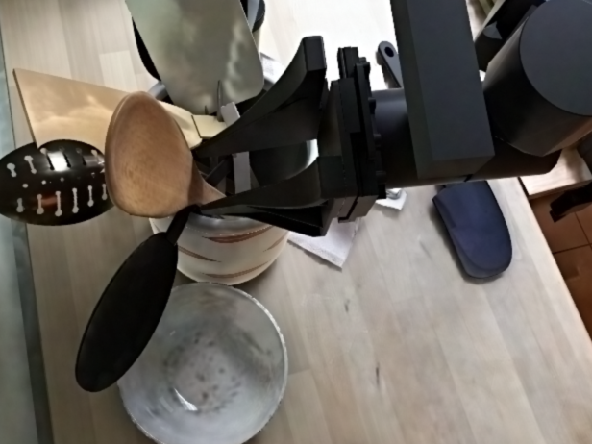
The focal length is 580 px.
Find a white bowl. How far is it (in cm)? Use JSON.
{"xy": [235, 370], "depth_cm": 53.9}
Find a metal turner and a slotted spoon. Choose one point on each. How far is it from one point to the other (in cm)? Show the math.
Metal turner: at (182, 36), depth ≈ 42.5 cm
Slotted spoon: at (4, 185), depth ≈ 33.4 cm
Difference in the image plane ≈ 14.4 cm
Depth difference = 42.5 − 33.4 = 9.1 cm
Distance = √(difference in the image plane² + depth difference²) = √(14.4² + 9.1²) = 17.0 cm
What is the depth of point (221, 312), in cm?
54.0
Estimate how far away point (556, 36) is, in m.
0.248
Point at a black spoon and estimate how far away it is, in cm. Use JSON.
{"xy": [120, 337], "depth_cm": 38.6}
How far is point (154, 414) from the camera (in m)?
0.493
